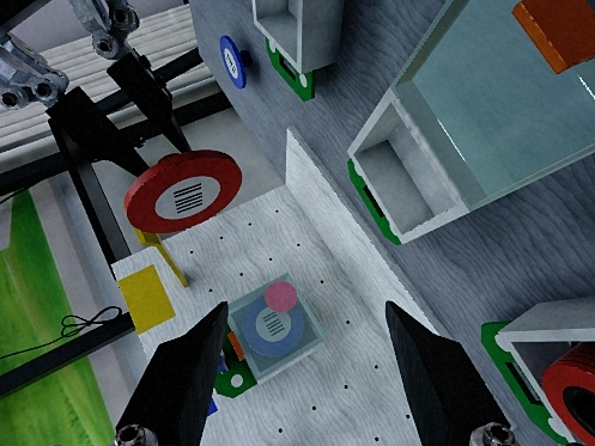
For the pack located at x=265, y=322 and the tv stand located at x=10, y=178, which is farther from the camera?

The tv stand

distance the surface at x=35, y=263 and the red cap located at x=176, y=190
A rough figure will do.

114 centimeters

Is it the clamshell box located at x=313, y=32 or the surface at x=35, y=263 that's farther from the camera?

The surface at x=35, y=263

How much more distant from the viewpoint is the blue cap located at x=235, y=59 than the red cap located at x=176, y=190? A rough figure will do.

24 centimeters

How far from the camera would you say the surface at x=175, y=69 is? A rough figure will do.

100 centimeters

Say which is more distant from the camera: the surface at x=159, y=249 or the surface at x=398, y=42.

The surface at x=159, y=249

